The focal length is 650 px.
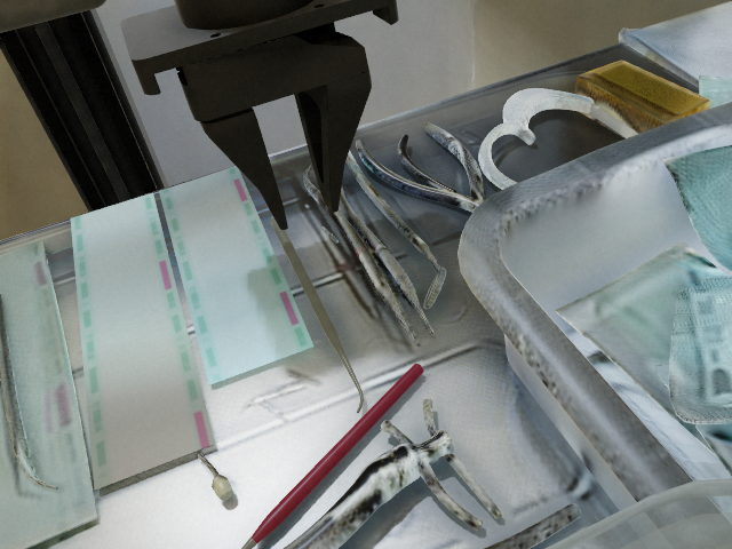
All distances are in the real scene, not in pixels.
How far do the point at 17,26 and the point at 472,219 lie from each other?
0.516 m

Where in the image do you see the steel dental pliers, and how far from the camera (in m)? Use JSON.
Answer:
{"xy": [412, 188], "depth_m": 0.364}

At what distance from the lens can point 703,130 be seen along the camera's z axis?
0.267 m

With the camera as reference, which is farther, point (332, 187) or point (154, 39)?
point (332, 187)

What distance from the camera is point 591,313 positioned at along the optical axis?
0.262 meters

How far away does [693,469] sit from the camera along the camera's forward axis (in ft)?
0.784

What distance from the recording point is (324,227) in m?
0.356

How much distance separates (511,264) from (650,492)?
11.0cm

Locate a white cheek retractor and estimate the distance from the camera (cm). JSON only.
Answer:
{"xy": [528, 102], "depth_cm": 40.0}

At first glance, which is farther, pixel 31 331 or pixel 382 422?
pixel 31 331

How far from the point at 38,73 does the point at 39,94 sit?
22mm

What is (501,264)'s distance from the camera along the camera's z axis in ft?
0.740

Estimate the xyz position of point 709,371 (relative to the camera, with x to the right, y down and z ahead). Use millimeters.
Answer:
(112, 32, 214)

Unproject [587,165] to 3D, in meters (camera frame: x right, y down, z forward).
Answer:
(0.088, -0.043, 0.259)

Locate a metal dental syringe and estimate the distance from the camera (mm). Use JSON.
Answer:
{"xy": [380, 490], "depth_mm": 235}

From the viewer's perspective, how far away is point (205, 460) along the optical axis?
0.264m

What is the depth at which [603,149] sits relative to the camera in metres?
0.266

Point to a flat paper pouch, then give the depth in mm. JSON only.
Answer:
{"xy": [230, 247], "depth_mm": 352}

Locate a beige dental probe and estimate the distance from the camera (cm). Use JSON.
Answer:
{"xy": [333, 334], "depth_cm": 29.8}

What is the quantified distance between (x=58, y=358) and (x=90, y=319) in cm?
2.5

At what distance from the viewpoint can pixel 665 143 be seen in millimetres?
264

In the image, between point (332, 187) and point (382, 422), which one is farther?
point (332, 187)
